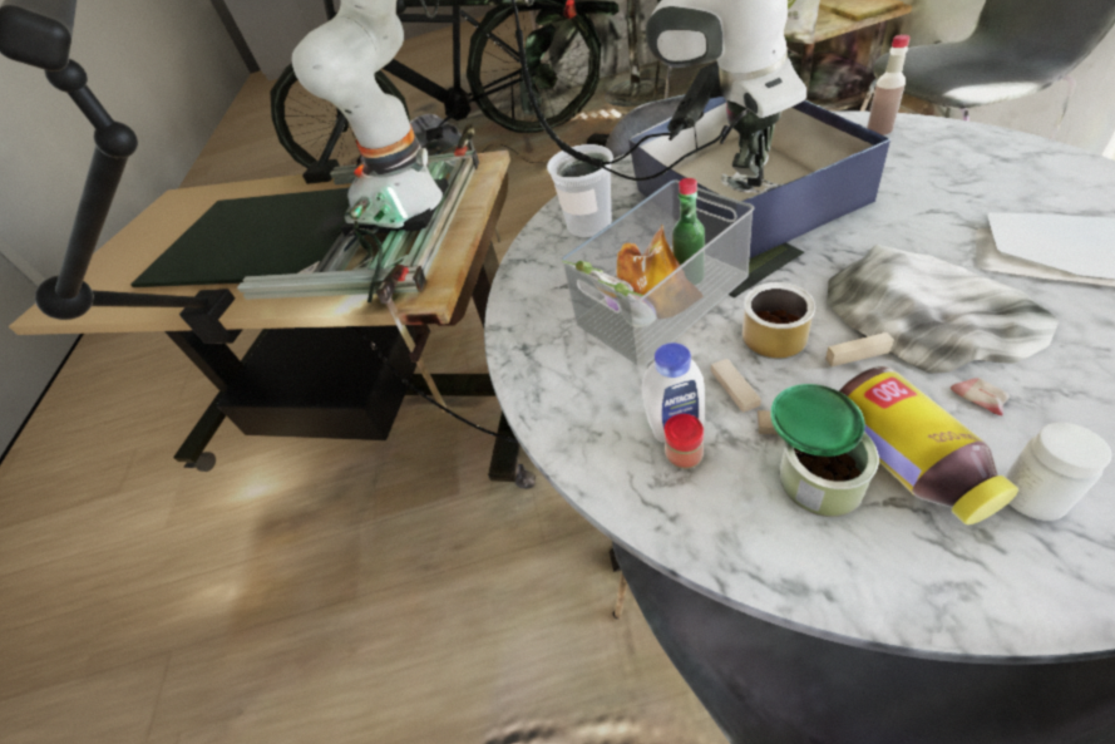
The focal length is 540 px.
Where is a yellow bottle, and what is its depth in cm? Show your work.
Pixel: (893, 414)
Edges: (888, 470), (939, 406)
Size in the image = sqrt((939 - 888)^2 + (470 - 406)^2) = 82 px
Actual size: about 8.2 cm
Distance = focal length * actual size / size in the image = 540 * 8.2 / 82 = 54.0 cm
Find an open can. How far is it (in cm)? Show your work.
Pixel: (783, 338)
Edges: (776, 359), (780, 282)
Size in the image = sqrt((780 - 776)^2 + (359 - 282)^2) = 77 px
Actual size: about 10.6 cm
Distance = focal length * actual size / size in the image = 540 * 10.6 / 77 = 74.3 cm
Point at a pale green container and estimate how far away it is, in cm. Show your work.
Pixel: (814, 481)
Edges: (781, 483), (876, 471)
Size in the image = sqrt((876 - 781)^2 + (483 - 471)^2) = 96 px
Actual size: about 9.4 cm
Distance = focal length * actual size / size in the image = 540 * 9.4 / 96 = 52.9 cm
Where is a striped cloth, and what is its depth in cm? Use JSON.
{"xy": [896, 282], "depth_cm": 70.9}
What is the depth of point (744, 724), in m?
0.681
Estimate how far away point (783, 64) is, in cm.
72.6
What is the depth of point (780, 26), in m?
0.686
